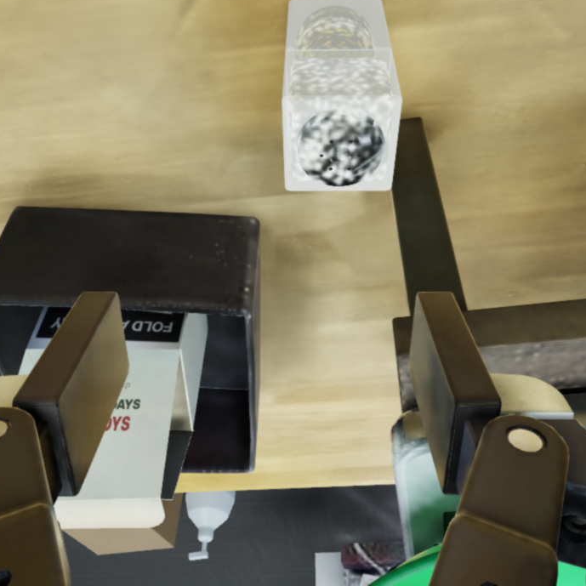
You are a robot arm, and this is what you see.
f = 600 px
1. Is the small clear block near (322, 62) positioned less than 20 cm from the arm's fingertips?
Yep
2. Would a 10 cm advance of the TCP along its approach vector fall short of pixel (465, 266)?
Yep
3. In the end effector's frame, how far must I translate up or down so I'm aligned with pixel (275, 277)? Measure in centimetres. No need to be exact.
Down 9 cm
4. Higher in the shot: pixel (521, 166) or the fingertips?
Pixel (521, 166)
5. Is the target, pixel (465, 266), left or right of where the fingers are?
Right
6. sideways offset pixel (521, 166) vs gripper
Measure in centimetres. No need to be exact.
Right 12 cm
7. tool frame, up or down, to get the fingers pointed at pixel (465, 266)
Down
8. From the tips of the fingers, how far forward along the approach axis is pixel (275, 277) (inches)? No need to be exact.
About 8 in
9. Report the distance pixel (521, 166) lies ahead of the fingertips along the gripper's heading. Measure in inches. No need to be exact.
About 7 in
